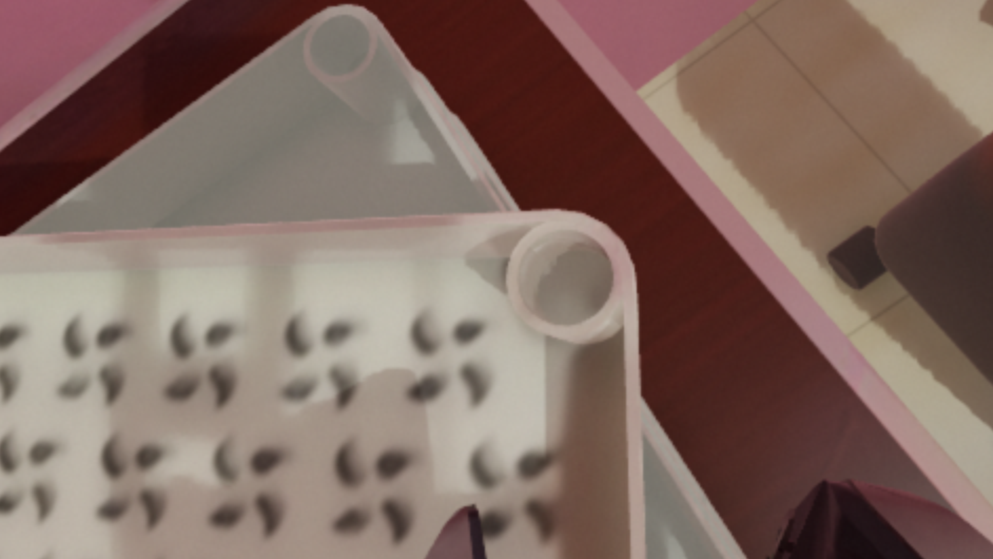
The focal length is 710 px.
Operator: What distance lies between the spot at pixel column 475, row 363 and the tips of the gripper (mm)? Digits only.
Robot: 43
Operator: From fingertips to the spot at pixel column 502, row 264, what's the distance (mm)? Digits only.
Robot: 52
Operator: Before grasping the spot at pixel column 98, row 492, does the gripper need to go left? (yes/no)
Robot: yes
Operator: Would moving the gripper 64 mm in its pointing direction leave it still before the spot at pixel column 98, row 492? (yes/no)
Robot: no
